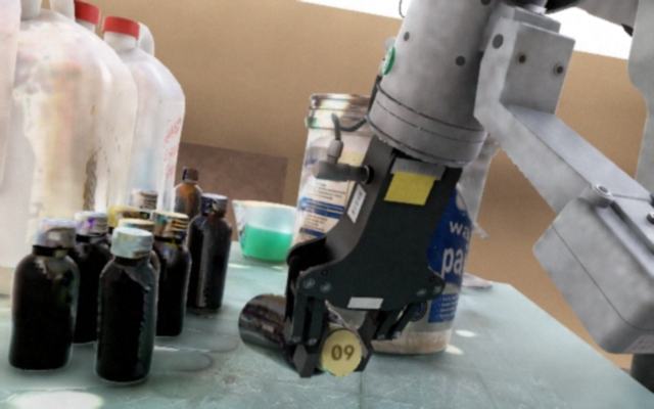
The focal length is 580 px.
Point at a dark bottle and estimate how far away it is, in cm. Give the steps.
Pixel: (132, 342)
Endpoints: (98, 318), (156, 321)
Size in the image = √((156 − 98)² + (321 − 318)²) = 58 px
True size ≈ 3.9 cm
Depth = focal length × true size ÷ size in the image = 580 × 3.9 ÷ 58 = 39.0 cm
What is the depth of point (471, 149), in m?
0.266
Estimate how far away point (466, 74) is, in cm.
24.4
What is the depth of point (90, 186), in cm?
57.8
